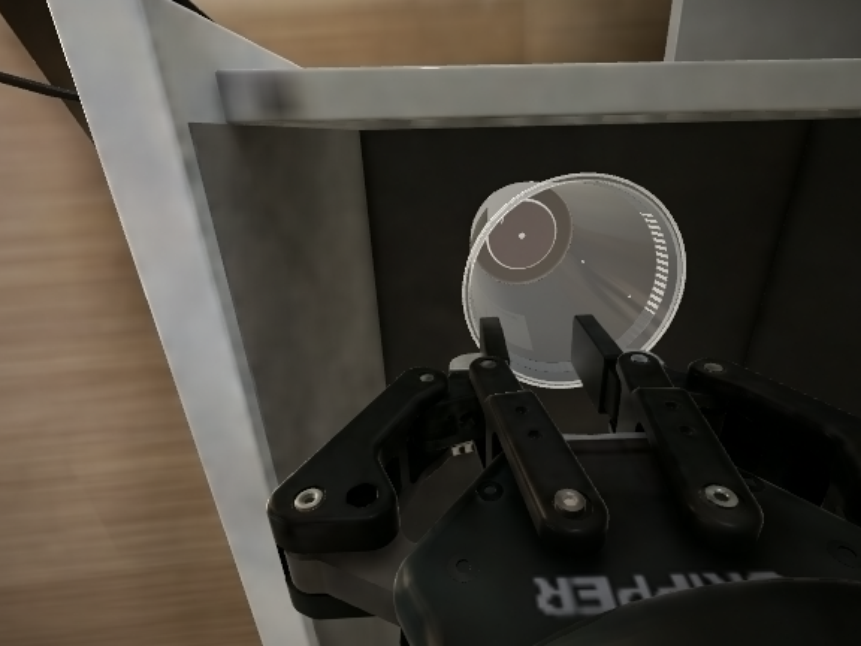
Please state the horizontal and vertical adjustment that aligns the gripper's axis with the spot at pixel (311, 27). You'd move 16.4 cm left and 16.5 cm up.
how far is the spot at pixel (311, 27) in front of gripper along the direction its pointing Estimated 31.6 cm.
